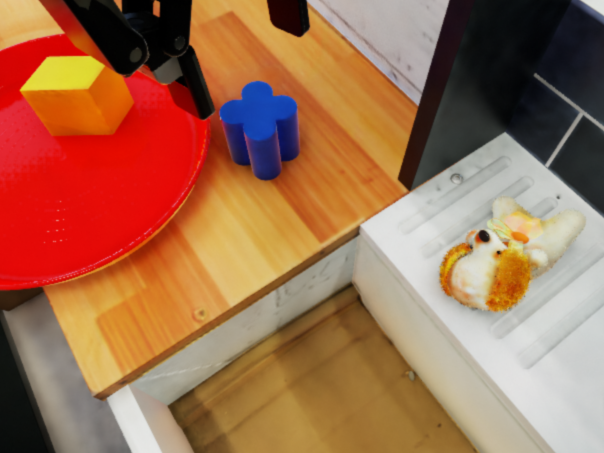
What's the camera depth reading for the blue block @ (x=249, y=142)? [cm]
Answer:
26.9
Could you estimate how far the yellow block @ (x=49, y=92) is from the camera? [cm]
Answer:
28.3
Tell me the distance from the viewpoint to point (x=71, y=405). [cm]
Answer:
79.8
I want the depth gap: how far behind point (x=458, y=273) is point (x=294, y=42)? [cm]
Answer:
11.2
Judging from the image, how far is the blue block @ (x=249, y=142) from point (x=71, y=405)? [cm]
Answer:
70.4
Give the 3D distance separating point (x=241, y=248) and the yellow block @ (x=49, y=92). [cm]
Answer:
13.9
I want the one farther from the camera, point (x=90, y=358) or point (x=124, y=21).
Answer:
point (x=90, y=358)
